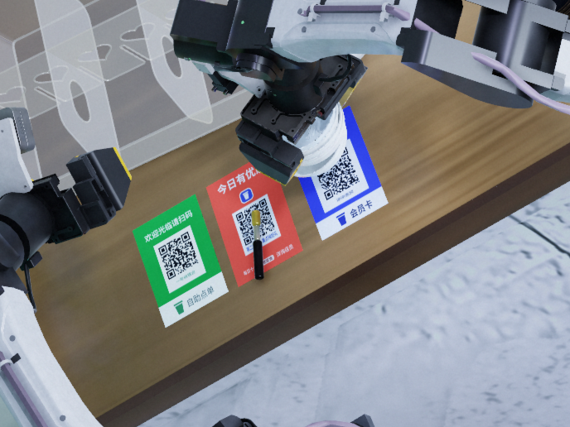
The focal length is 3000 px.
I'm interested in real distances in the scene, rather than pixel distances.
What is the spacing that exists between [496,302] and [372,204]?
1.223 feet

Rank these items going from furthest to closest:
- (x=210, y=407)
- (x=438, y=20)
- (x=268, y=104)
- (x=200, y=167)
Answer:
1. (x=210, y=407)
2. (x=200, y=167)
3. (x=268, y=104)
4. (x=438, y=20)

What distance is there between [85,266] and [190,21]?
17.67 inches

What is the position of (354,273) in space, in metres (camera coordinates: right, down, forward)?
(0.069, 0.059, 2.969)

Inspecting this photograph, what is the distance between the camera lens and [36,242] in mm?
2708

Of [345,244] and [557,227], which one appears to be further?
[557,227]

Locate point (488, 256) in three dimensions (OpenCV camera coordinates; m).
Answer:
(0.216, 0.045, 3.183)

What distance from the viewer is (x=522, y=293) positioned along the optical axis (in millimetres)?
3294

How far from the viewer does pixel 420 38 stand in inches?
98.80

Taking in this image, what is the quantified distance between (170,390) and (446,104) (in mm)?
416

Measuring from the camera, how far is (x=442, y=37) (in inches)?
98.84

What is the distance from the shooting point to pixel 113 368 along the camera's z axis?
10.058 ft

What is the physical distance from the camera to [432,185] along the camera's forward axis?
2.939 meters

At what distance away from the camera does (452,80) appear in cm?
253.6

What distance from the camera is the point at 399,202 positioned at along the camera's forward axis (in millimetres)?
2952

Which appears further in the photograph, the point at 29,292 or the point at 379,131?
the point at 379,131

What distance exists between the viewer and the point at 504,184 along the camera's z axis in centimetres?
290.8

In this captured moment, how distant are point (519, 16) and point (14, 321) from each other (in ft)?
1.646

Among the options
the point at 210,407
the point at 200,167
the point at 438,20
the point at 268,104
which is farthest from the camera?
the point at 210,407

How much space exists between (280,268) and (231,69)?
0.362m

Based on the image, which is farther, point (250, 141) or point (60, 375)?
point (250, 141)

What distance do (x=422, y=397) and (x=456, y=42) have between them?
3.291 ft

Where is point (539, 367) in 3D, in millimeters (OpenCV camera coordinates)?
(296, 179, 3487)
